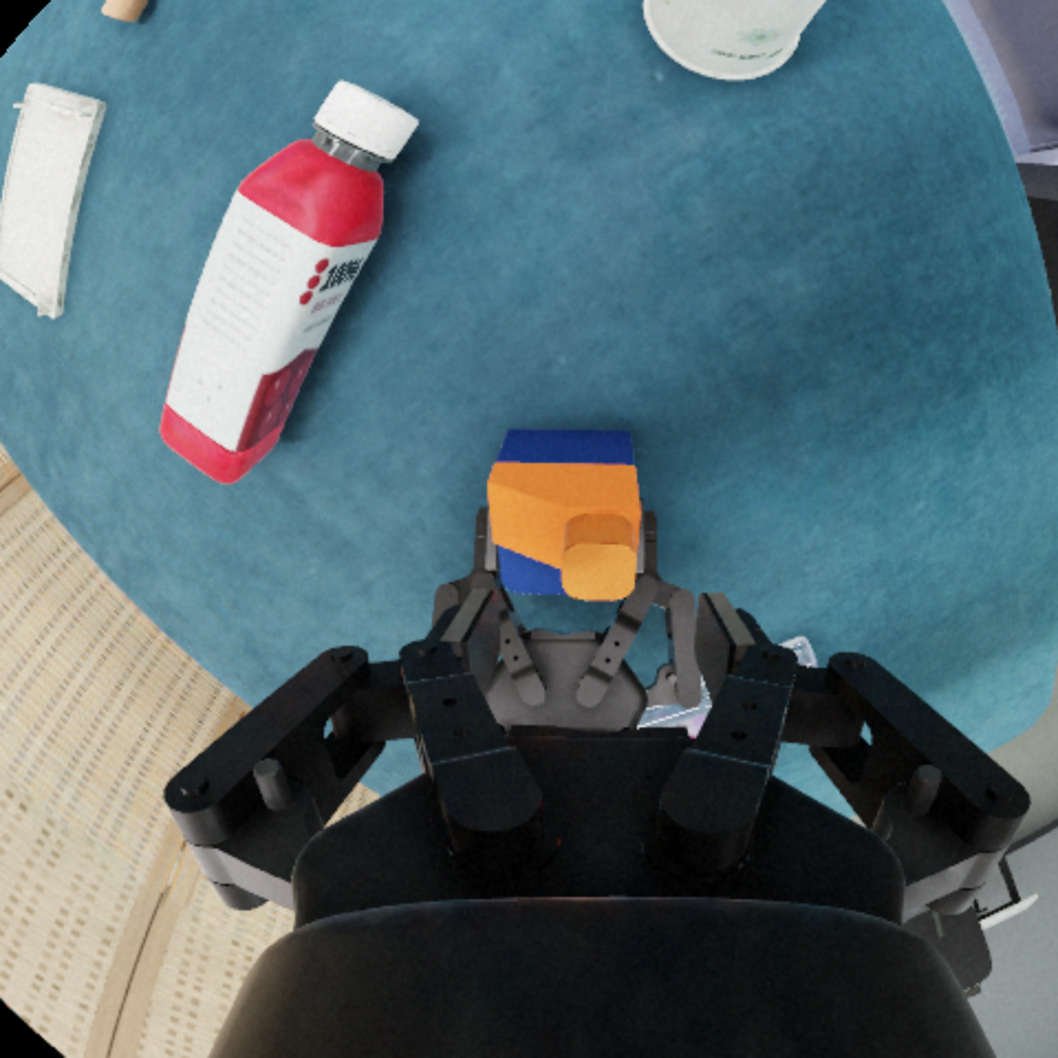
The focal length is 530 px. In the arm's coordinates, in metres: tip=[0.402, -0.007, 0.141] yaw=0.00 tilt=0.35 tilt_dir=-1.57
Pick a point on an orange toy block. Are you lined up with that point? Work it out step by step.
Orange toy block: pixel (600, 552)
Spot straight below the gripper: (598, 512)
Offset right in the image ≈ 0.001 m
Offset up in the image ≈ -0.005 m
Image right, in the arm's axes = (cos(yaw), sin(yaw)) = (cos(0.00), sin(0.00)) = (1.000, 0.000)
Image up, in the arm's axes = (-sin(yaw), cos(yaw)) = (0.000, 1.000)
Move = offset right × image right + offset up × image up = 0.001 × (1.000, 0.000) + (-0.005) × (0.000, 1.000) = (0.001, -0.005) m
Goal = tip + move = (0.402, -0.007) + (0.001, -0.005) = (0.403, -0.012) m
Length of the move = √(0.001² + (-0.005)²) = 0.005 m
Lined up (within 0.02 m)? 0.005 < 0.02, so yes
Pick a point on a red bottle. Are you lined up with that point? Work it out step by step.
Red bottle: pixel (305, 272)
Spot straight below the gripper: (598, 512)
Offset right in the image ≈ -0.115 m
Offset up in the image ≈ 0.096 m
Image right, in the arm's axes = (cos(yaw), sin(yaw)) = (cos(0.00), sin(0.00)) = (1.000, 0.000)
Image up, in the arm's axes = (-sin(yaw), cos(yaw)) = (0.000, 1.000)
Move = offset right × image right + offset up × image up = -0.115 × (1.000, 0.000) + 0.096 × (0.000, 1.000) = (-0.115, 0.096) m
Goal = tip + move = (0.402, -0.007) + (-0.115, 0.096) = (0.287, 0.089) m
Length of the move = √((-0.115)² + 0.096²) = 0.150 m
Lined up (within 0.02 m)? 0.150 ≥ 0.02, so no
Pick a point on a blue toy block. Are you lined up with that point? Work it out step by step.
Blue toy block: pixel (536, 441)
Spot straight below the gripper: (598, 512)
Offset right in the image ≈ -0.031 m
Offset up in the image ≈ 0.001 m
Image right, in the arm's axes = (cos(yaw), sin(yaw)) = (cos(0.00), sin(0.00)) = (1.000, 0.000)
Image up, in the arm's axes = (-sin(yaw), cos(yaw)) = (0.000, 1.000)
Move = offset right × image right + offset up × image up = -0.031 × (1.000, 0.000) + 0.001 × (0.000, 1.000) = (-0.031, 0.001) m
Goal = tip + move = (0.402, -0.007) + (-0.031, 0.001) = (0.371, -0.006) m
Length of the move = √((-0.031)² + 0.001²) = 0.031 m
Lined up (within 0.02 m)? 0.031 ≥ 0.02, so no
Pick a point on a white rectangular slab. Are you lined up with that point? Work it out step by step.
White rectangular slab: pixel (54, 305)
Spot straight below the gripper: (598, 512)
Offset right in the image ≈ -0.362 m
Offset up in the image ≈ 0.119 m
Image right, in the arm's axes = (cos(yaw), sin(yaw)) = (cos(0.00), sin(0.00)) = (1.000, 0.000)
Image up, in the arm's axes = (-sin(yaw), cos(yaw)) = (0.000, 1.000)
Move = offset right × image right + offset up × image up = -0.362 × (1.000, 0.000) + 0.119 × (0.000, 1.000) = (-0.362, 0.119) m
Goal = tip + move = (0.402, -0.007) + (-0.362, 0.119) = (0.040, 0.112) m
Length of the move = √((-0.362)² + 0.119²) = 0.381 m
Lined up (within 0.02 m)? 0.381 ≥ 0.02, so no
